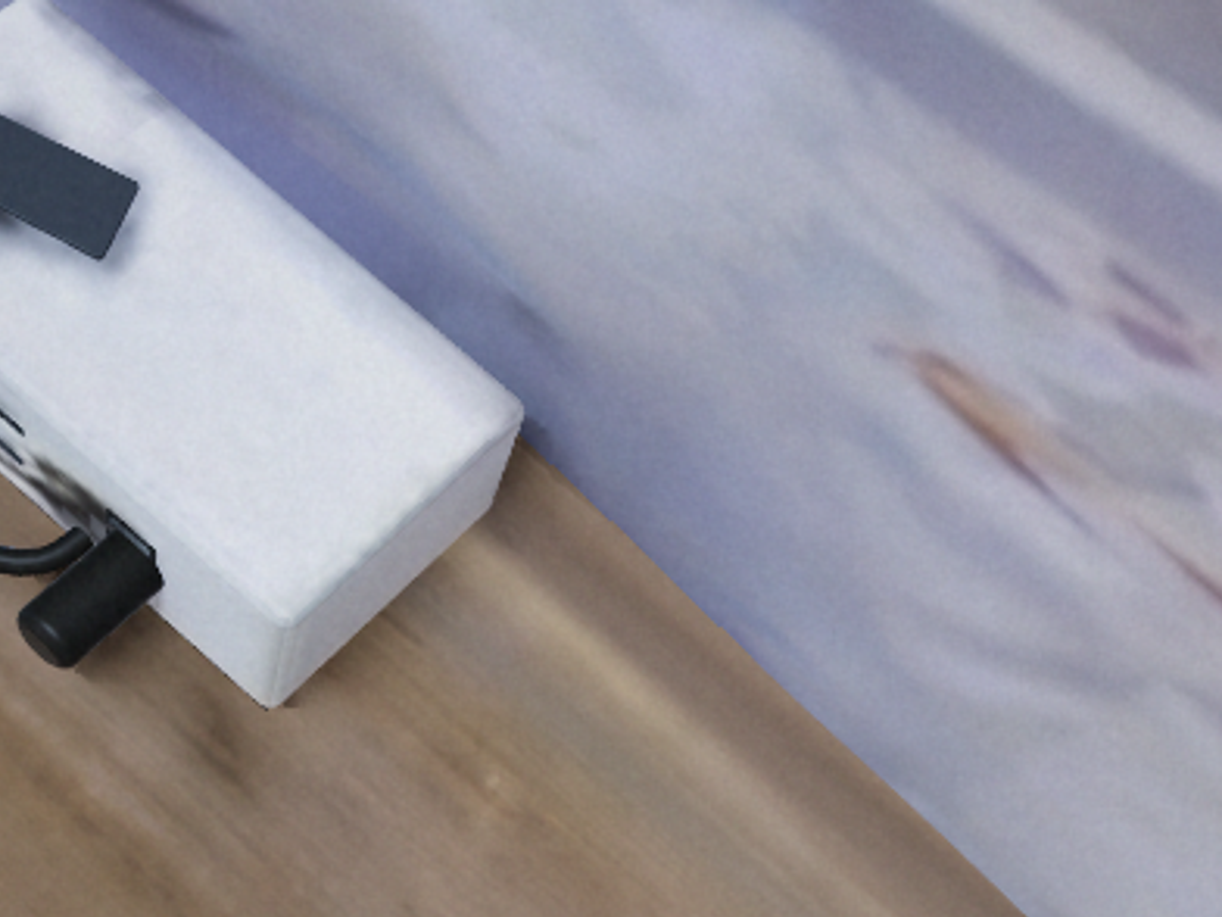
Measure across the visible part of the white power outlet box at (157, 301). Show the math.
True size ≈ 8.0 cm
Edges: (3, 474), (264, 182)
Apparent size = sqrt((264 - 3)^2 + (474 - 182)^2) = 392 px
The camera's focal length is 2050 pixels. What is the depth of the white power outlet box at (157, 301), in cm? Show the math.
Distance from the camera = focal length * true size / apparent size = 2050 * 8.0 / 392 = 41.8 cm
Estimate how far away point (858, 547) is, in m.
0.392
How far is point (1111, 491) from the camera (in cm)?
33.0
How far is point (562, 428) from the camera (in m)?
0.450
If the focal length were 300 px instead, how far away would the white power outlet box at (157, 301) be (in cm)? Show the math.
Distance from the camera = focal length * true size / apparent size = 300 * 8.0 / 392 = 6.1 cm
